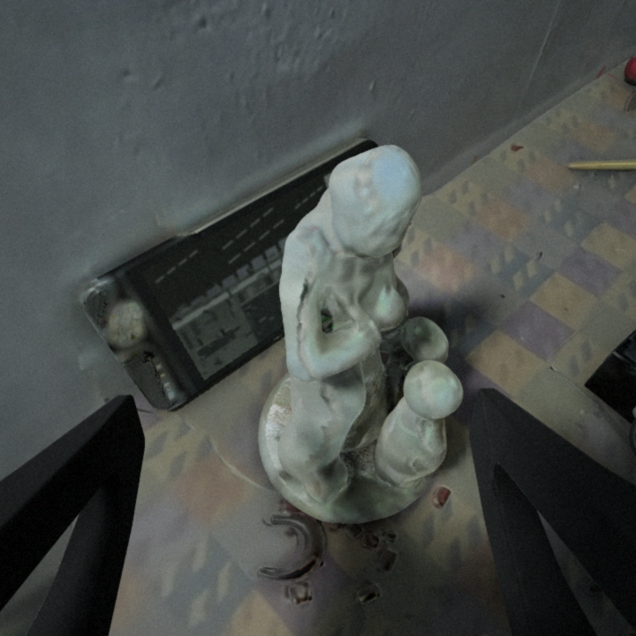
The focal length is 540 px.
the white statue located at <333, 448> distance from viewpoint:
8 inches.
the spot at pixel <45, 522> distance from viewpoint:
3 inches.
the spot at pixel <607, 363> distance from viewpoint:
9 inches.
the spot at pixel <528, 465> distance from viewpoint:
3 inches.
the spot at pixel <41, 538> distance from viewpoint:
3 inches.
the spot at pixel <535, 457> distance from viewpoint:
3 inches.
